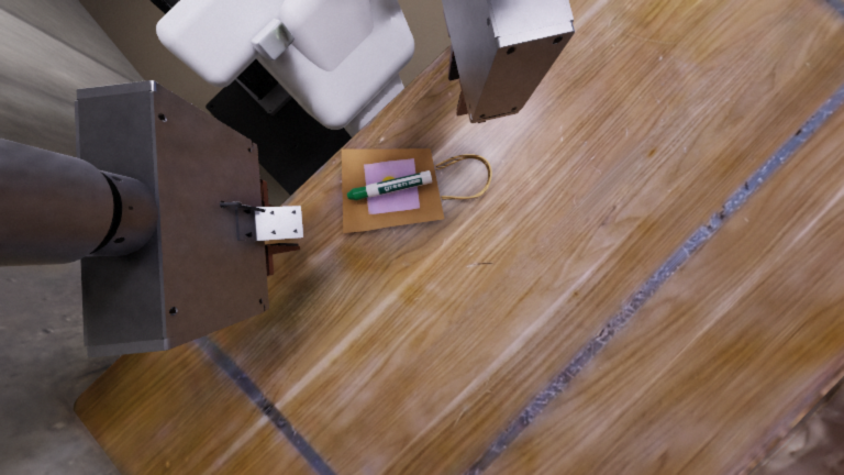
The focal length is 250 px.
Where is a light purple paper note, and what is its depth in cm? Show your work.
Position in the image: (407, 201)
Endpoints: (368, 205), (418, 197)
Size in pixels = sqrt((418 - 368)**2 + (205 - 197)**2) = 51 px
Real size ~ 7.6 cm
Depth = focal length * real size / size in pixels = 250 * 7.6 / 51 = 37.3 cm
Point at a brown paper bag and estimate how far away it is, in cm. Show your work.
Position in the image: (352, 176)
Endpoints: (416, 148), (417, 223)
Size in pixels = sqrt((417 - 416)**2 + (223 - 148)**2) = 75 px
Real size ~ 11.4 cm
Depth = focal length * real size / size in pixels = 250 * 11.4 / 75 = 38.0 cm
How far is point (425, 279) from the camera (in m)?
0.37
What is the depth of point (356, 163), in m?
0.37
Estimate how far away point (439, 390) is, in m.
0.36
